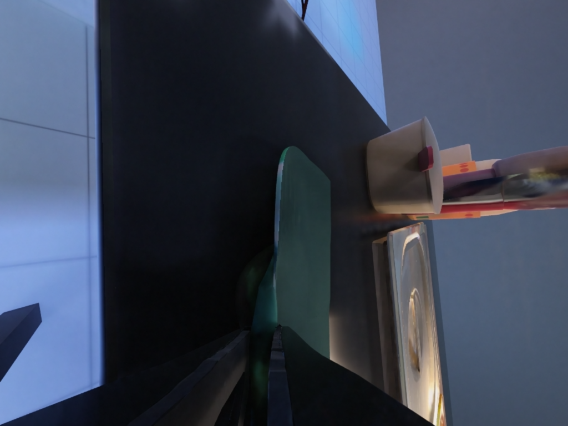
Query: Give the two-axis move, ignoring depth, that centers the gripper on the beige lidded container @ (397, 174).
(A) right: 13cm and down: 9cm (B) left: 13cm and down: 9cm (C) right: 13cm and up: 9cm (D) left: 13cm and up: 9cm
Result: C
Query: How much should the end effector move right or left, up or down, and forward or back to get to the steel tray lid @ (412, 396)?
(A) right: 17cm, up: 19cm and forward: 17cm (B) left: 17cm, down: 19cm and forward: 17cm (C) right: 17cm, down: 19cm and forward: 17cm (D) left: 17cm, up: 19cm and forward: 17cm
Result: C
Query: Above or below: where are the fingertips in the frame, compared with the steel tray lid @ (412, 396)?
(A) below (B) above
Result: B
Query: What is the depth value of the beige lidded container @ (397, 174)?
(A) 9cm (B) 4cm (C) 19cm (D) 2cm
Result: C
